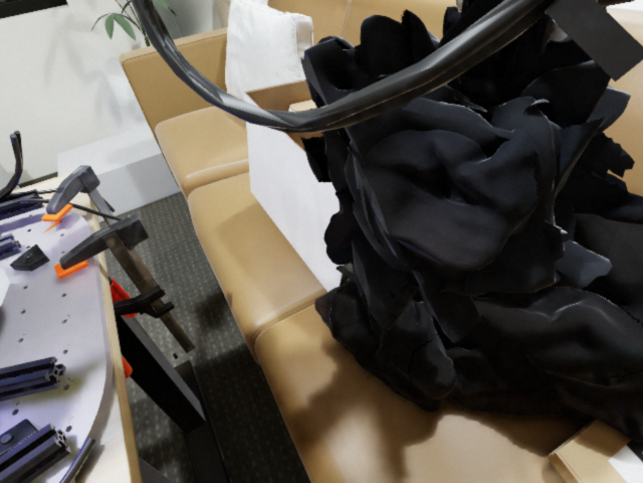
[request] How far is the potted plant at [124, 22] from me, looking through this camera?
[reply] 161.5 centimeters
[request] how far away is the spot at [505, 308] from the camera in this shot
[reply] 48.6 centimeters
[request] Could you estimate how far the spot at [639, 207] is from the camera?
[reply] 23.2 centimeters
